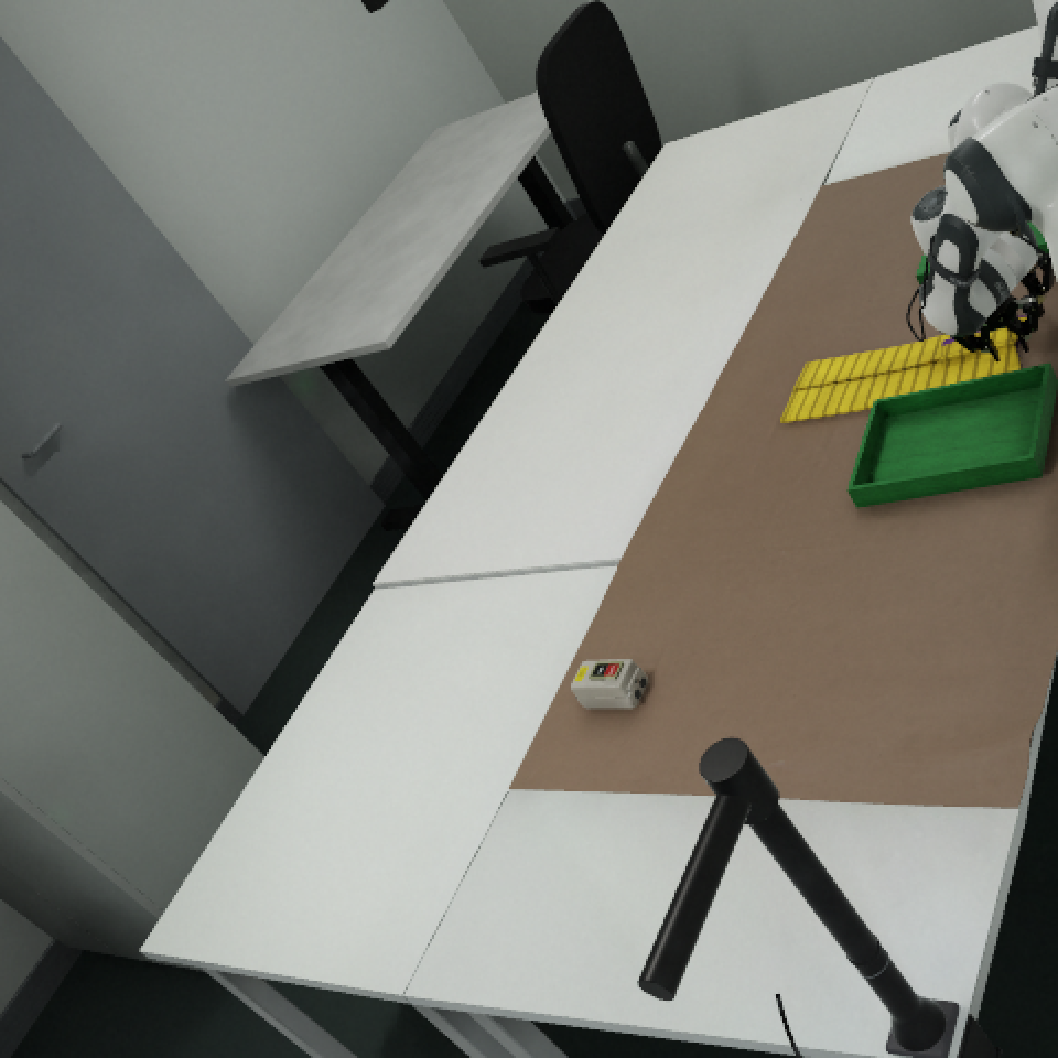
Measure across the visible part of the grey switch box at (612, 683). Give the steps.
Physical size ≈ 11.7 cm
Opposite edges: (571, 685), (647, 682)
Size in the image = √((647 − 571)² + (685 − 682)²) = 76 px
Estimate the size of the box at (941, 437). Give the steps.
Physical size ≈ 29.9 cm
Opposite edges: (859, 451), (1051, 419)
Size in the image = √((1051 − 859)² + (451 − 419)²) = 195 px
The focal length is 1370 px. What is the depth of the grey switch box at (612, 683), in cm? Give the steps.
Distance from the camera = focal length × physical size / size in the image = 1370 × 11.7 / 76 = 210.9 cm
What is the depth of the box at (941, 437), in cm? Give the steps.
Distance from the camera = focal length × physical size / size in the image = 1370 × 29.9 / 195 = 210.1 cm
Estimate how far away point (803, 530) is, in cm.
215.7
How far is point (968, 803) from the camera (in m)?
1.622
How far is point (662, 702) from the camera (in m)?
2.029
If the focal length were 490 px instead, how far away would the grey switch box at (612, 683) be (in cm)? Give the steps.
Distance from the camera = focal length × physical size / size in the image = 490 × 11.7 / 76 = 75.4 cm
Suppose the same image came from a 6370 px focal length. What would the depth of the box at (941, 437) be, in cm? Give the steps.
Distance from the camera = focal length × physical size / size in the image = 6370 × 29.9 / 195 = 976.7 cm
